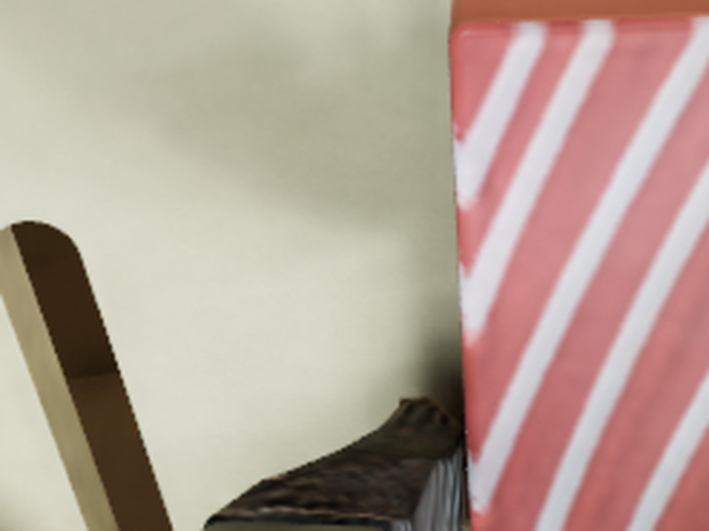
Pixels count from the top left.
Which sits further from the lens, the salmon slice near (635, 167) or the point at (30, 61)?
=> the point at (30, 61)
How much deeper does the point at (245, 440) sit in the image than the point at (650, 27) (cm)? Round it.
=> about 6 cm
Can you tell how far the point at (124, 4) is from the camera (cm)? Round it.
=> about 16 cm
Find the real distance, not the image one, between the point at (124, 4) and the salmon slice near (635, 167). I need it in cm. Round it.
=> about 5 cm
Which is further off, the point at (271, 44) or the point at (664, 251)?
=> the point at (271, 44)
What depth would a depth sensor at the camera report for the point at (489, 233) (cm)? Round it.
=> about 13 cm
need distance the point at (650, 27) to the point at (245, 440)
I need it in cm. Round it.
=> about 7 cm
